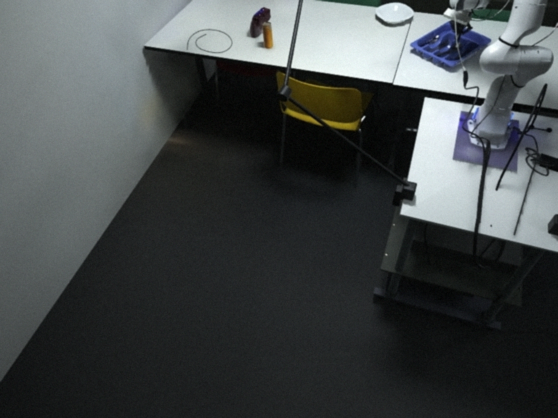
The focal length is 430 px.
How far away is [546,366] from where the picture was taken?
6.655ft

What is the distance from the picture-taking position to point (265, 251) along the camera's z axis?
250.6 cm

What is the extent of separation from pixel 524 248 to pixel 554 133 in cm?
77.9

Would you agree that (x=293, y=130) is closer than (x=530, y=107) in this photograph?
No

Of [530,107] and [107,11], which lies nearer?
[530,107]

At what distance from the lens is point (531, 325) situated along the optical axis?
2151 millimetres

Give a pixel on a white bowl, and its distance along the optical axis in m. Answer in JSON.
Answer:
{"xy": [383, 11], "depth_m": 2.632}

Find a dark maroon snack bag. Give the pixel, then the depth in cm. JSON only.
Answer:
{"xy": [255, 25], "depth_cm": 250.0}

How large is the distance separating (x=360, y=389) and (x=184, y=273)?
1.119 m

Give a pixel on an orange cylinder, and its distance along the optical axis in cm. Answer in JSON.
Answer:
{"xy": [267, 38], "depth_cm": 242.9}

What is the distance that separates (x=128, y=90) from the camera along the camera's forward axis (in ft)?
8.492

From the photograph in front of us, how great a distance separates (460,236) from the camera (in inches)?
79.94

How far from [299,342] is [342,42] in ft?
5.518

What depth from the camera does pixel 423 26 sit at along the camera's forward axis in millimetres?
2536

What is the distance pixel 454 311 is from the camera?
7.044 ft

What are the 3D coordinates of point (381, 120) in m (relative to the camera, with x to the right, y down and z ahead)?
(0.750, -0.649, 3.143)

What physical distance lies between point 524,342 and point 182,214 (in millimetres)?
2002

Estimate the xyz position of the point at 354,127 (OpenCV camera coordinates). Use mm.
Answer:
(428, -460, 2427)

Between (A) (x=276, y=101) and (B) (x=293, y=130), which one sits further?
(A) (x=276, y=101)

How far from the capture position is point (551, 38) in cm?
238.4

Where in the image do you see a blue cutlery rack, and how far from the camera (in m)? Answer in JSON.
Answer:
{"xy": [448, 35], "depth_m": 2.409}
